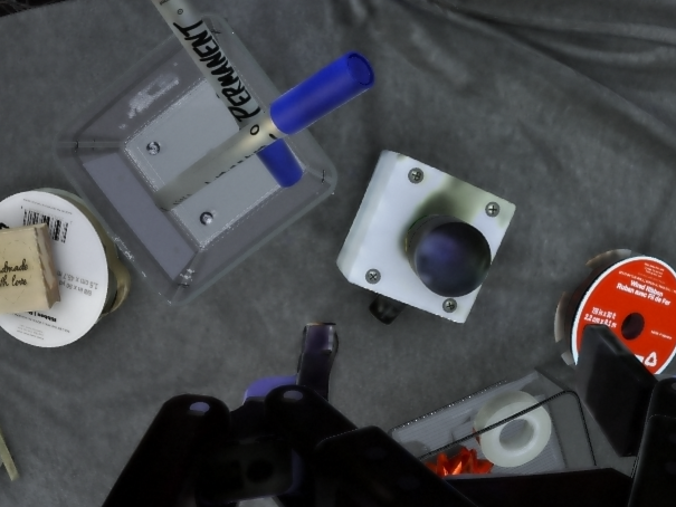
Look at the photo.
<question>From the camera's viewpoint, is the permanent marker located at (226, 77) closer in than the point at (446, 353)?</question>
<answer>yep</answer>
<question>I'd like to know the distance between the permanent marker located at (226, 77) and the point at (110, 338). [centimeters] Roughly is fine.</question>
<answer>about 21 centimeters</answer>
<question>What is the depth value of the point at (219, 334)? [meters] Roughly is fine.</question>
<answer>about 0.37 meters</answer>
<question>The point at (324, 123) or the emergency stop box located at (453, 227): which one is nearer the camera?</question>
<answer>the emergency stop box located at (453, 227)</answer>
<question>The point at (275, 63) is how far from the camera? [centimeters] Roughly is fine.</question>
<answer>about 33 centimeters</answer>
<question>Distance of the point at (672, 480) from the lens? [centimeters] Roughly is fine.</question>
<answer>about 8 centimeters</answer>
